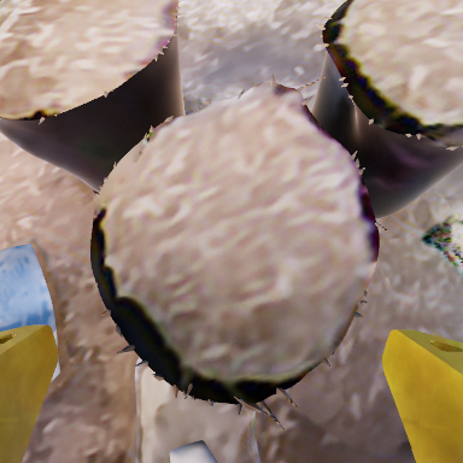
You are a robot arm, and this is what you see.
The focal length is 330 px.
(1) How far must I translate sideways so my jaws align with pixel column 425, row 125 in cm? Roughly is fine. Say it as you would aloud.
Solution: right by seven centimetres
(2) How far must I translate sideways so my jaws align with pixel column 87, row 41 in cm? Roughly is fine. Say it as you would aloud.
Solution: left by five centimetres
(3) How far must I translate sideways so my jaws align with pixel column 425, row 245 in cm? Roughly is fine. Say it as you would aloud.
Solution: right by fourteen centimetres
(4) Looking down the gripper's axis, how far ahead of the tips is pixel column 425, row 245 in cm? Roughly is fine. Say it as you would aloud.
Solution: twelve centimetres
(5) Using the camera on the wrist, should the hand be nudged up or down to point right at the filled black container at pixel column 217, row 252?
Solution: up
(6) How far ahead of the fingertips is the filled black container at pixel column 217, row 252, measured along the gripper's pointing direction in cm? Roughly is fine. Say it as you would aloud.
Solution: two centimetres
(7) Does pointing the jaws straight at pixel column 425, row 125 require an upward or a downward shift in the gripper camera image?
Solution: up
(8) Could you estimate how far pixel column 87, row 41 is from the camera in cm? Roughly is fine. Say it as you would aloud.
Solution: fourteen centimetres
